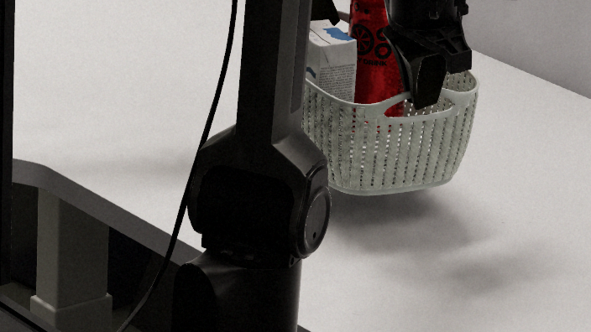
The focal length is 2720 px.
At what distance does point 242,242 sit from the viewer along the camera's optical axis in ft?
6.818

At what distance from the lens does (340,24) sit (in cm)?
295.8

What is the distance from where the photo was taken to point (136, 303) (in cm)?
394.8

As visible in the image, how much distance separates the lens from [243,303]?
6.729 feet

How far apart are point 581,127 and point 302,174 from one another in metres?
0.738

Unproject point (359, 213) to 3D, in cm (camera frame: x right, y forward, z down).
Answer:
(5.8, 246.4, 4.3)

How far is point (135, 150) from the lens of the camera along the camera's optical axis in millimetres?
2579

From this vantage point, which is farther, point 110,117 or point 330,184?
point 110,117

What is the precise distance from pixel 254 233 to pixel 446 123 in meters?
0.400

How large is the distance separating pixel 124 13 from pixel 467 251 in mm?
695

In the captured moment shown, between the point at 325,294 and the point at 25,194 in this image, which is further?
the point at 25,194

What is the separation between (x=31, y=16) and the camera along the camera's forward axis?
2.929 m

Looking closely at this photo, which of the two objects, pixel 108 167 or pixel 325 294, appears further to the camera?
pixel 108 167

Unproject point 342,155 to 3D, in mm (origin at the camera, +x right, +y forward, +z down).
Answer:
(42, 2384, -9)

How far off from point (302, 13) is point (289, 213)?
5.87 inches

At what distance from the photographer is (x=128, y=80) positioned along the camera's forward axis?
2757 millimetres

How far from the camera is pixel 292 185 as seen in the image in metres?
2.024

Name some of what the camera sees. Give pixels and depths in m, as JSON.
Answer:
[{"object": "green basket", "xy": [455, 128], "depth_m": 2.406}]
